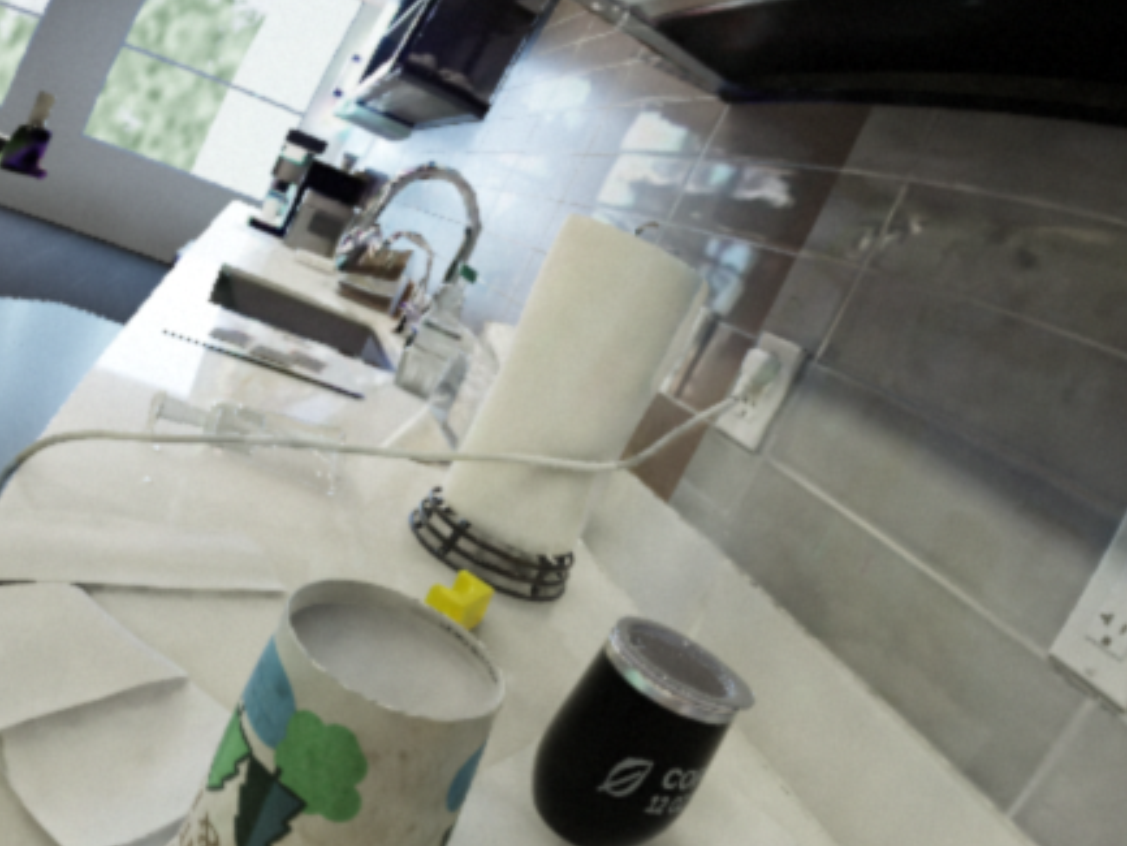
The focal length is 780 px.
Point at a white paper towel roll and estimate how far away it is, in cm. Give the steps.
Location: (568, 334)
Edge pixels: (515, 328), (655, 394)
Span in the image = √((655 - 515)² + (394 - 328)²) = 155 px
Real span ≈ 13.9 cm
Distance from the camera = focal length × real span / span in the image = 780 × 13.9 / 155 = 69.9 cm
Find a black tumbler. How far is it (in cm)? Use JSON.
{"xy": [651, 748], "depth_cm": 36.6}
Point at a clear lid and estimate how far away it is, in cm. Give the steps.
Location: (685, 680)
Edge pixels: (614, 625), (751, 707)
Span in the image = √((751 - 614)² + (707 - 625)²) = 160 px
Real span ≈ 8.1 cm
Distance from the camera = focal length × real span / span in the image = 780 × 8.1 / 160 = 39.5 cm
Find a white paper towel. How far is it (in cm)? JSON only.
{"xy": [230, 566], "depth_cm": 49.2}
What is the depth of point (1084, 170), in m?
0.51
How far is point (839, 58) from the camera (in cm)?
72.9
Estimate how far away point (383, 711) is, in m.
0.16
